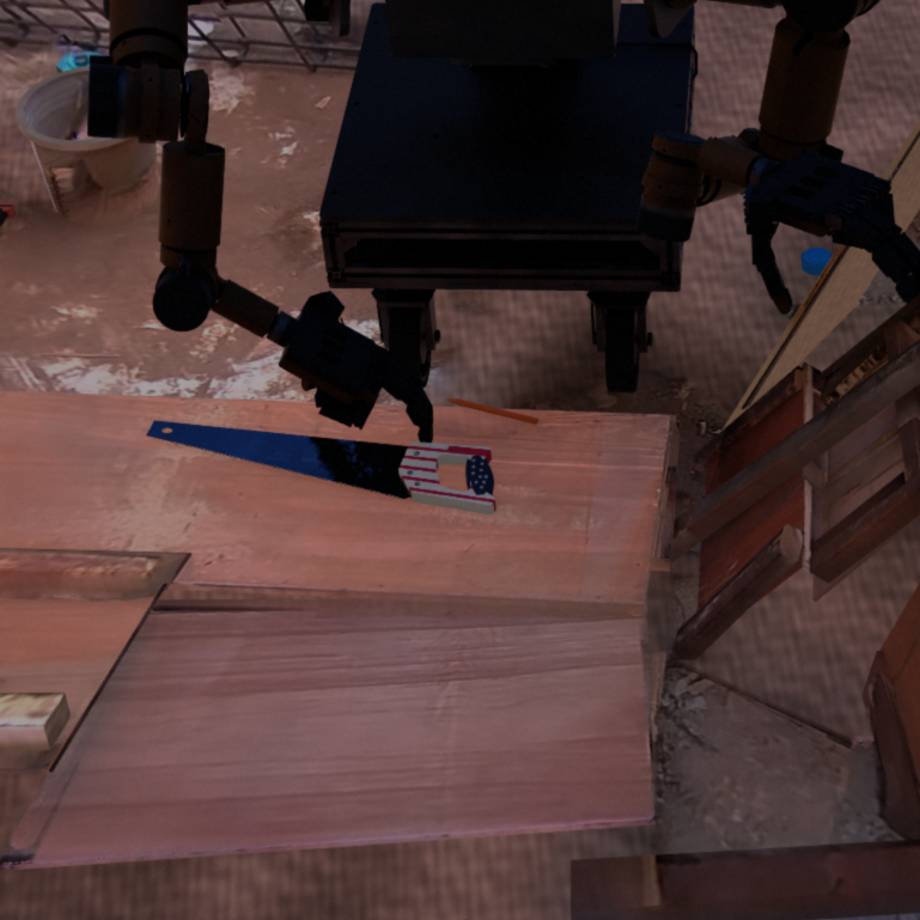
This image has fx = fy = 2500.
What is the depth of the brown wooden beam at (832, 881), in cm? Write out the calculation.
Actual size ≈ 9.3 cm
Endpoints: (830, 844), (835, 918)
Apparent size = √((835 - 830)² + (918 - 844)²) = 74 px
Distance = focal length × actual size / apparent size = 2500 × 9.3 / 74 = 314.2 cm
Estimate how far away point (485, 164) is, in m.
3.793
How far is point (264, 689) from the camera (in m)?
3.358
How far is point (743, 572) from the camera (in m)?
3.488
